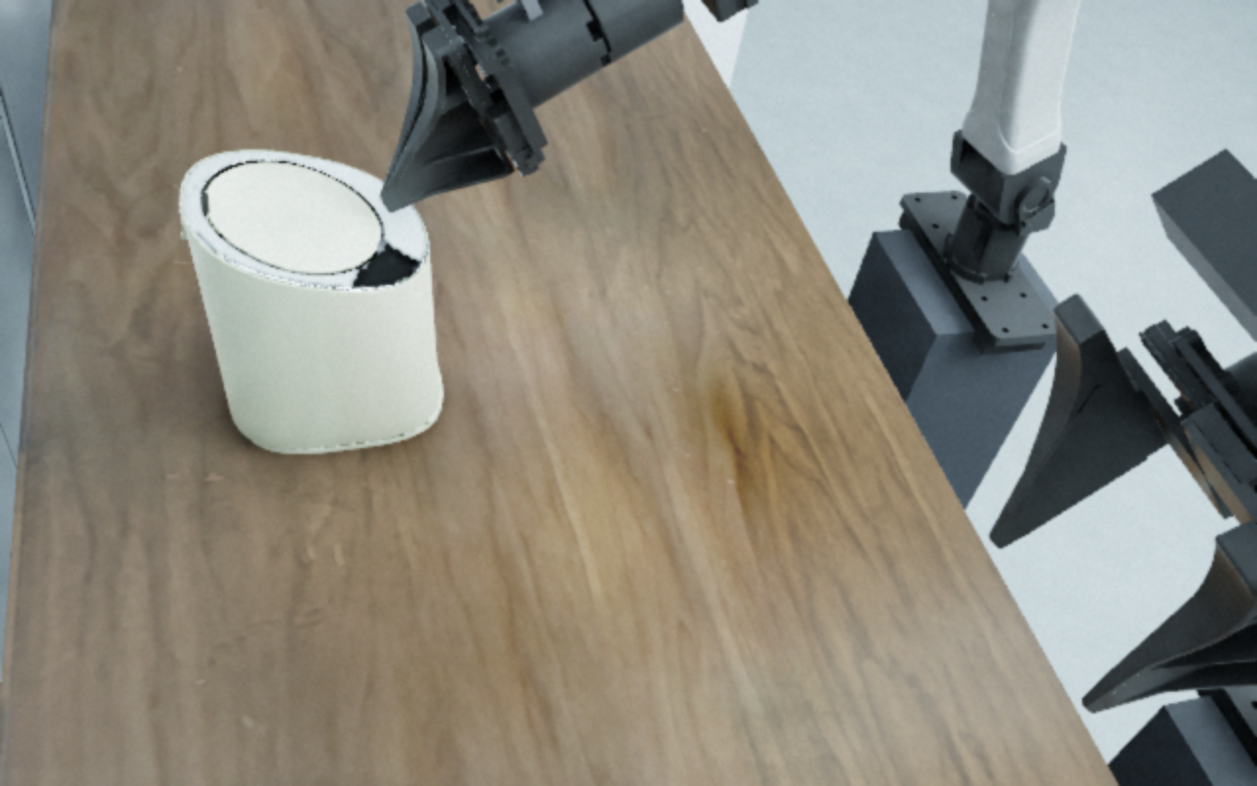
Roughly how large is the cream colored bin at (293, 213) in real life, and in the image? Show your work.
Physical span ≈ 18.2 cm
Edge pixels: (298, 155), (321, 447)
Span in the image = sqrt((321 - 298)^2 + (447 - 155)^2) = 293 px
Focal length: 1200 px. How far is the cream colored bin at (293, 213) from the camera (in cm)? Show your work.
Depth = focal length * physical span / span in the image = 1200 * 18.2 / 293 = 74.5 cm
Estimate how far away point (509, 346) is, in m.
0.856
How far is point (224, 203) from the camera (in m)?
0.689
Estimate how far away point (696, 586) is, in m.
0.739
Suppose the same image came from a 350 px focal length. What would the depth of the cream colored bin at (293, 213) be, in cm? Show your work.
Depth = focal length * physical span / span in the image = 350 * 18.2 / 293 = 21.7 cm
